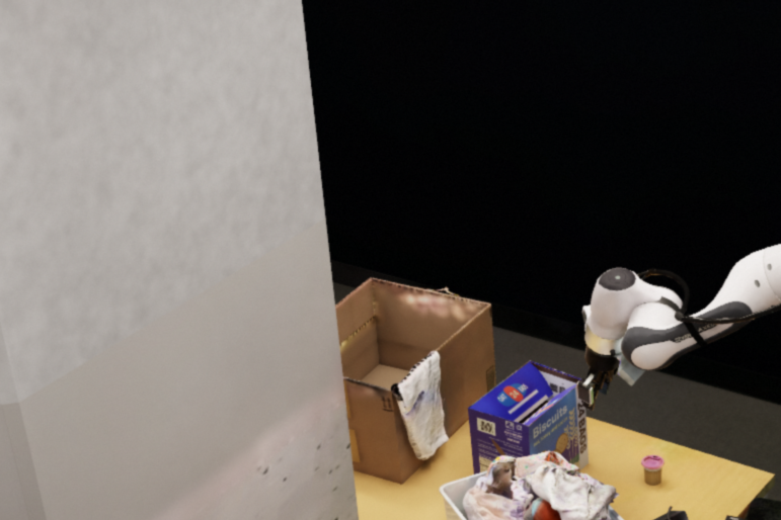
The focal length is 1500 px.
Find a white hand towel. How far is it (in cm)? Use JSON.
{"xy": [427, 432], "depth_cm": 355.4}
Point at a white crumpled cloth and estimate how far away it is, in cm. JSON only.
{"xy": [553, 485], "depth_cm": 309.6}
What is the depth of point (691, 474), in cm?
346.9
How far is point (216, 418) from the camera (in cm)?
258.3
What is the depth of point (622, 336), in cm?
297.9
